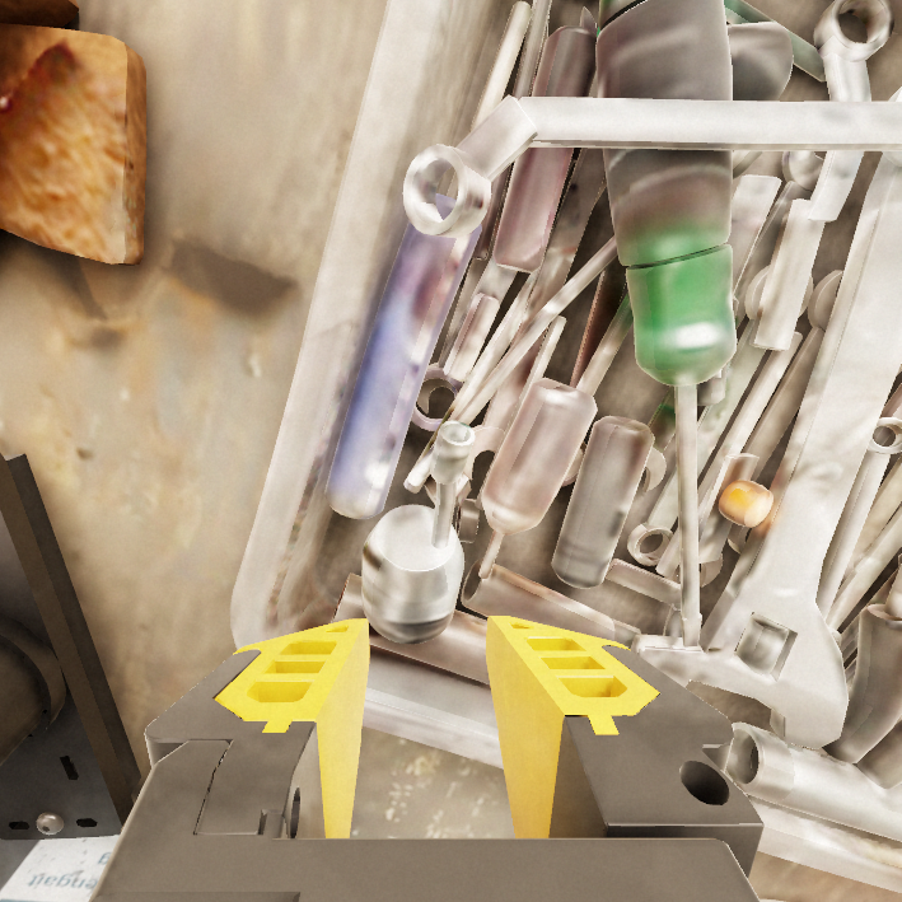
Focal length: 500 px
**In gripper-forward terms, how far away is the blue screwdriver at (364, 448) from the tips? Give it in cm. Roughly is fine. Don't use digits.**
Four centimetres

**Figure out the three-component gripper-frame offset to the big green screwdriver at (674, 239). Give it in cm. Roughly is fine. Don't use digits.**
Six centimetres to the right; eleven centimetres up; two centimetres forward

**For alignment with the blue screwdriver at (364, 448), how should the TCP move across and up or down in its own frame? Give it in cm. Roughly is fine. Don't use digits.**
Two centimetres to the left; four centimetres up

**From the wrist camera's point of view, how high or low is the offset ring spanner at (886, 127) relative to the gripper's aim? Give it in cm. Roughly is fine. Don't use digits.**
Thirteen centimetres up

